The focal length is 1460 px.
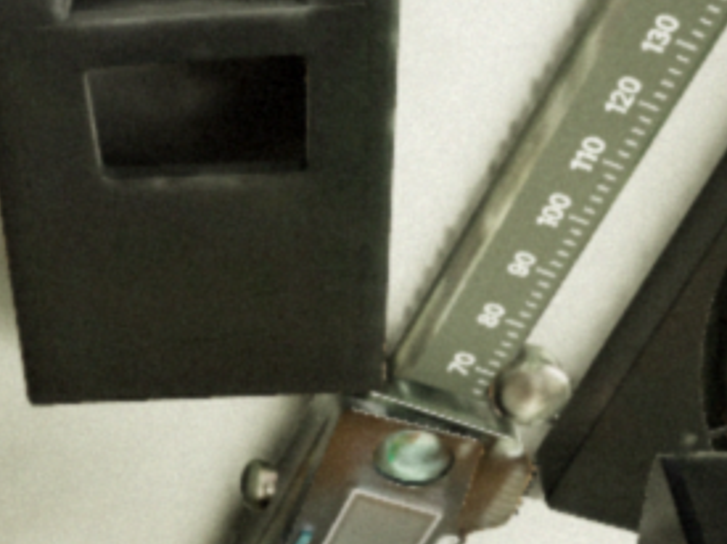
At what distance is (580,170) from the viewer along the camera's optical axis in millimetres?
210

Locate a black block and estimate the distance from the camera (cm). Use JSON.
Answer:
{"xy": [104, 19], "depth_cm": 15.1}

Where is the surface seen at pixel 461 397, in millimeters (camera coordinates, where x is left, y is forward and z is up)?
(-15, 231, -20)

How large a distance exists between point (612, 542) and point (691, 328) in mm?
57

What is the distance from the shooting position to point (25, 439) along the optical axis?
239mm

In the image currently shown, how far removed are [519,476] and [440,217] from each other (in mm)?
43

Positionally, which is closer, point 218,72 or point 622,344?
point 218,72

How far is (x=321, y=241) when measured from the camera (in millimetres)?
169

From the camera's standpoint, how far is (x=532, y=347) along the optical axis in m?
0.23

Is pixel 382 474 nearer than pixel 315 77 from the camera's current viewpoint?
No

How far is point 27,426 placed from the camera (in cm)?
23.7

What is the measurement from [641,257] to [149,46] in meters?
0.10

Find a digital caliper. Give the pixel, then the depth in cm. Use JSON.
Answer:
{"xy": [321, 516], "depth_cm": 23.1}

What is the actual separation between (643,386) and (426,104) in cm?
5.5

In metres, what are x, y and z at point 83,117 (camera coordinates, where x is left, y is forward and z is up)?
(0.030, 0.157, 0.017)

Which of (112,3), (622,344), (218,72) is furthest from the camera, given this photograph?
(622,344)

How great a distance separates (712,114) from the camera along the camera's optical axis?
21.5 cm

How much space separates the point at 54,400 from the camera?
7.03 inches

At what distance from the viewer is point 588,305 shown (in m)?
0.23
